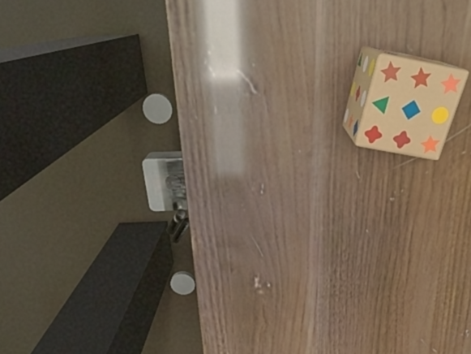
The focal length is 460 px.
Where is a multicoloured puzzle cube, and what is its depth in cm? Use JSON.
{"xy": [416, 95], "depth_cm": 28.0}
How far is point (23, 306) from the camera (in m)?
1.46
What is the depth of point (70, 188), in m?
1.28
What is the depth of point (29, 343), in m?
1.52
